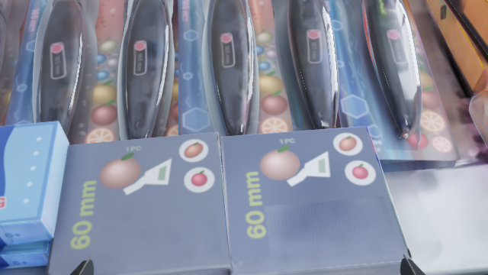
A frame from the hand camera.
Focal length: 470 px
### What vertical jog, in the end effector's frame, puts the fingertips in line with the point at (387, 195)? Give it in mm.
down: 40 mm

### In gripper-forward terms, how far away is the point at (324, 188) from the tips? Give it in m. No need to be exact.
0.08 m

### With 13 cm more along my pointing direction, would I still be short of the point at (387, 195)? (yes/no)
no

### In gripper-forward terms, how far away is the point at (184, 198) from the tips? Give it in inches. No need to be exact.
3 in

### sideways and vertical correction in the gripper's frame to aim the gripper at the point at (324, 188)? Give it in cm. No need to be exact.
right: 4 cm, down: 4 cm

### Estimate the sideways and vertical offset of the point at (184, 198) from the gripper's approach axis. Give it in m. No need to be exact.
left: 0.03 m, down: 0.04 m

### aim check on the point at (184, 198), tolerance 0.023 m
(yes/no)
no

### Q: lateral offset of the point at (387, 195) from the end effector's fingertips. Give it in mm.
right: 70 mm

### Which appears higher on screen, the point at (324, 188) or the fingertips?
the point at (324, 188)

